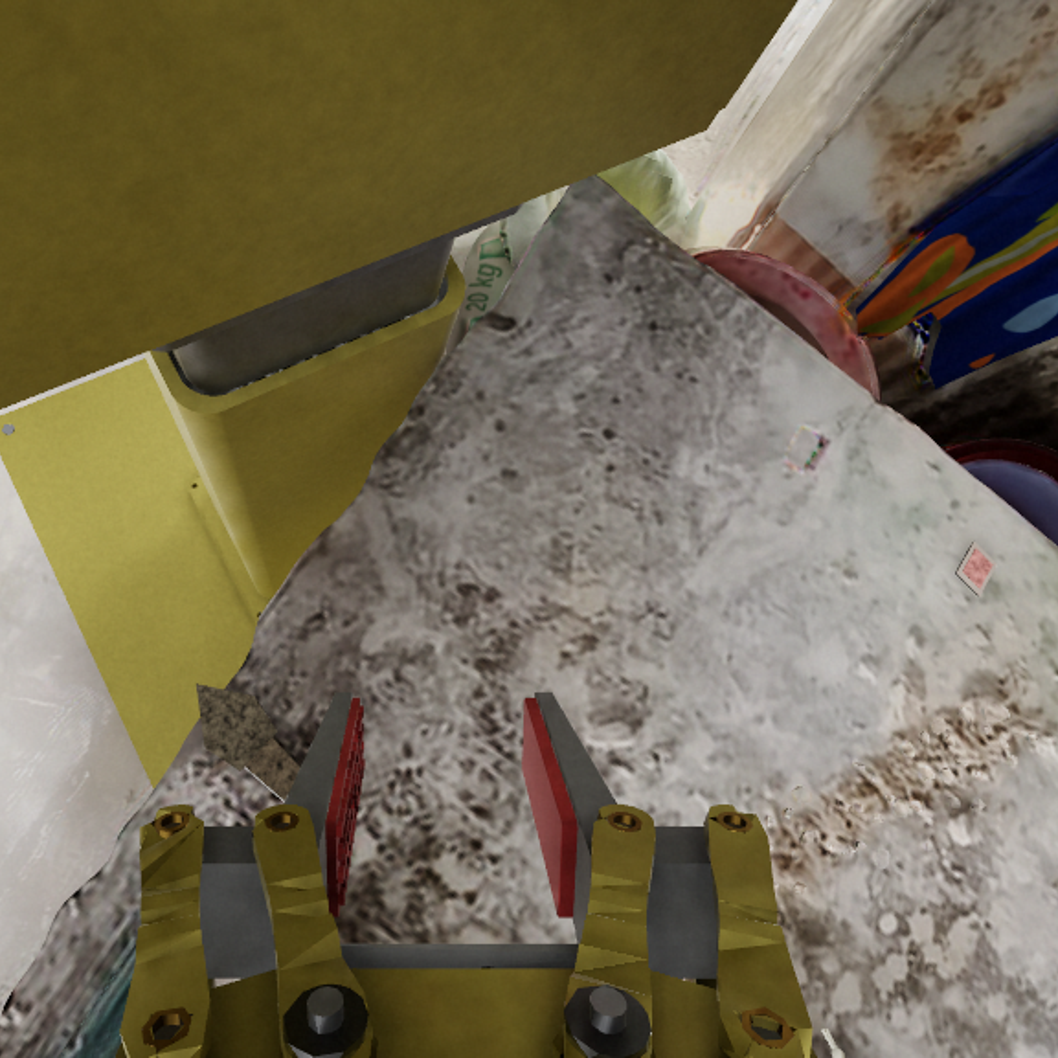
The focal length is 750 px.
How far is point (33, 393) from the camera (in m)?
0.22
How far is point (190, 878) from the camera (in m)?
0.12
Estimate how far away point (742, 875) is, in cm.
12.0
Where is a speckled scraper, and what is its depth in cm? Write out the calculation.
Pixel: (228, 739)
Edges: (227, 762), (263, 709)
Size in pixels = sqrt((263 - 227)**2 + (762 - 709)**2) = 64 px
Physical size ~ 2.6 cm
Distance from the camera = focal length * physical size / size in pixels = 750 * 2.6 / 64 = 30.5 cm
